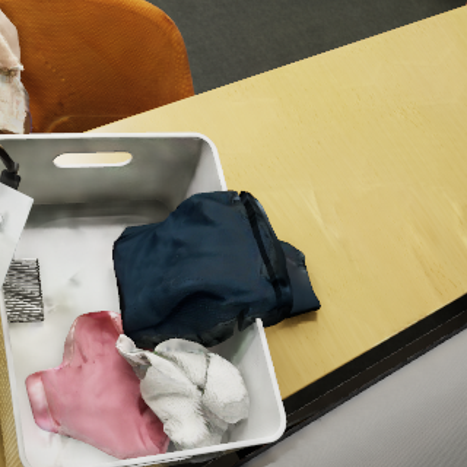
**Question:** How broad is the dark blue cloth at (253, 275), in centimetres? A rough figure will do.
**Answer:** about 21 cm

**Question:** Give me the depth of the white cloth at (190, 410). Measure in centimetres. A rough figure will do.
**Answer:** about 90 cm

